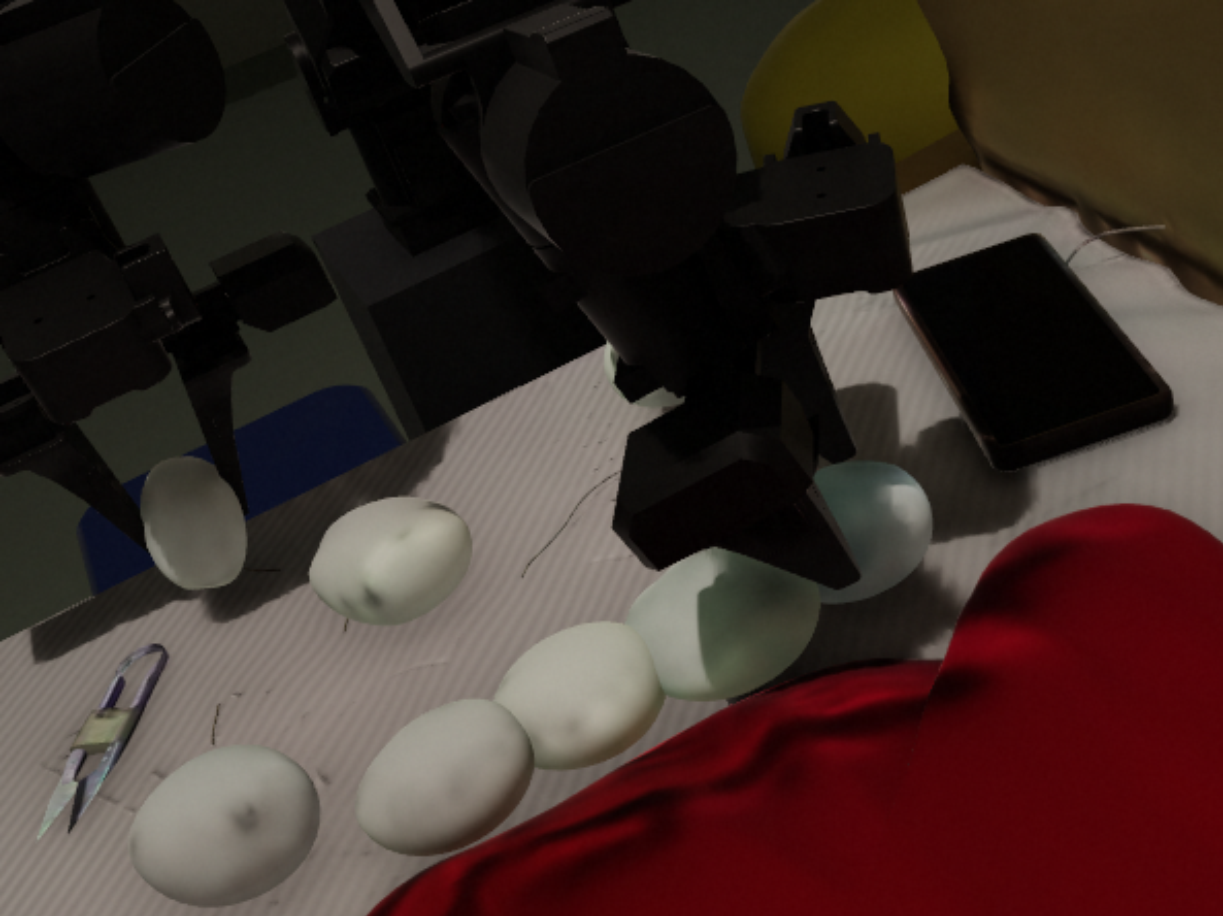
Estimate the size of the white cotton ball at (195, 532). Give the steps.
Physical size ≈ 5.8 cm
Endpoints: (180, 455), (206, 587)
Apparent size = sqrt((206 - 180)^2 + (587 - 455)^2) = 135 px
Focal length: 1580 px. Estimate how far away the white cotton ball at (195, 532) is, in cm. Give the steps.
Depth = focal length * physical size / apparent size = 1580 * 5.8 / 135 = 67.9 cm
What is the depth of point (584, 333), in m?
0.98
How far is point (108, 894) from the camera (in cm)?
56.1
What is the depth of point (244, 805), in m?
0.52
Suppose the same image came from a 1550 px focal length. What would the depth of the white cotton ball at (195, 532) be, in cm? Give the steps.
Depth = focal length * physical size / apparent size = 1550 * 5.8 / 135 = 66.6 cm
